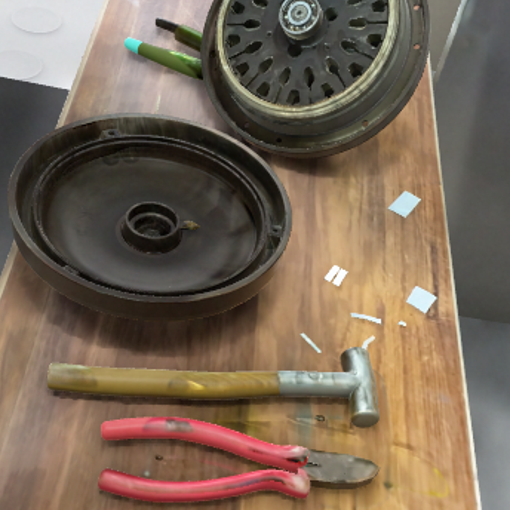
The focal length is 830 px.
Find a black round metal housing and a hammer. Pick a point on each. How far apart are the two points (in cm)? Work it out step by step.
Black round metal housing: at (125, 260), depth ~ 60.4 cm
Hammer: at (362, 372), depth ~ 58.6 cm
Difference across the image ~ 19.0 cm
Depth difference = 60.4 - 58.6 = 1.8 cm
Straight-line distance = sqrt(difference across the image**2 + depth difference**2) = sqrt(19.0**2 + 1.8**2) = 19.1 cm
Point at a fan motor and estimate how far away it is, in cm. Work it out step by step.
Position in the image: (332, 34)
Edges: (200, 53), (428, 53)
Apparent size = 428 - 200 = 228 px
Real size ~ 21.0 cm
Depth = focal length * real size / apparent size = 830 * 21.0 / 228 = 76.4 cm
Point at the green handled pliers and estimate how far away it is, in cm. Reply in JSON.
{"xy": [134, 45], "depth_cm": 79.8}
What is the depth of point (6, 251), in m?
0.827
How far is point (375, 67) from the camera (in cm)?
68.5
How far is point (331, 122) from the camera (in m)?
0.710
